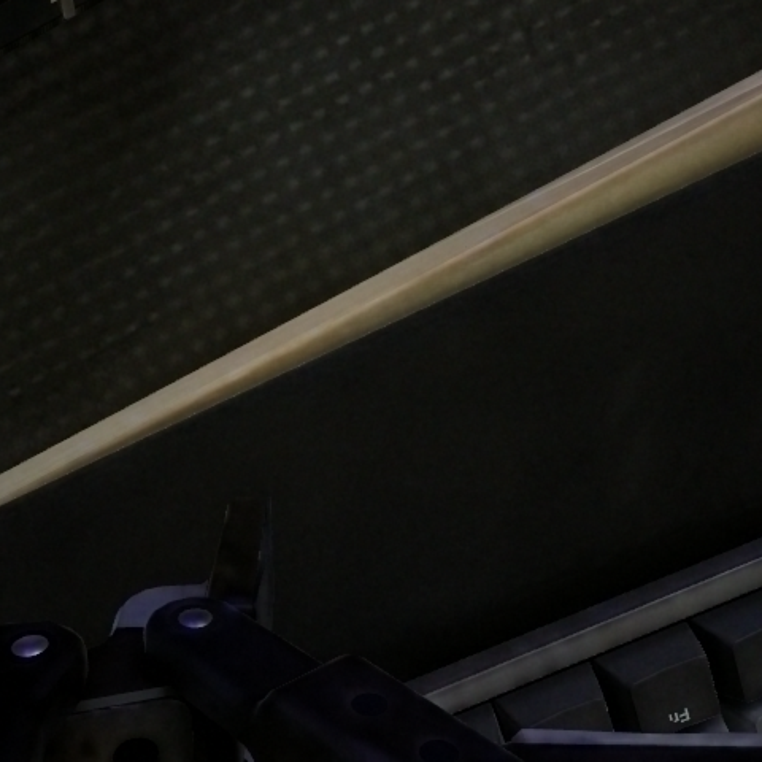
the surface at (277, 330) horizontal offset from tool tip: Left: 0.046 metres
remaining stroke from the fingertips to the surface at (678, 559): 0.048 metres
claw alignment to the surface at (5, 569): Left: 0.104 metres, then down: 0.024 metres
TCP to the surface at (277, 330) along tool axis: 0.063 metres
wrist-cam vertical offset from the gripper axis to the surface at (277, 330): Up: 0.020 metres
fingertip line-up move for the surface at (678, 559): Right: 0.051 metres, then down: 0.033 metres
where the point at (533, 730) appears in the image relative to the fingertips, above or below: Below
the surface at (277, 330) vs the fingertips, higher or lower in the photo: Higher
